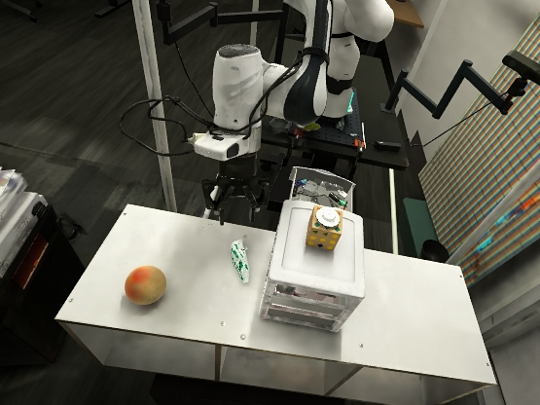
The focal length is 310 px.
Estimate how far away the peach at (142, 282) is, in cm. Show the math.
Physical size ≈ 7.5 cm
Opposite edges: (131, 271), (158, 298)
Size in the image = √((158 − 131)² + (298 − 271)²) = 38 px
Depth = focal length × physical size / size in the image = 310 × 7.5 / 38 = 61.2 cm
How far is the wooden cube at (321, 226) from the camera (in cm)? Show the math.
Physical size ≈ 6.3 cm
Opposite edges: (308, 224), (341, 231)
Size in the image = √((341 − 308)² + (231 − 224)²) = 34 px
Depth = focal length × physical size / size in the image = 310 × 6.3 / 34 = 57.4 cm
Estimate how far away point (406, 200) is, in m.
2.019
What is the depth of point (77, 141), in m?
2.024
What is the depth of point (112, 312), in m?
0.616
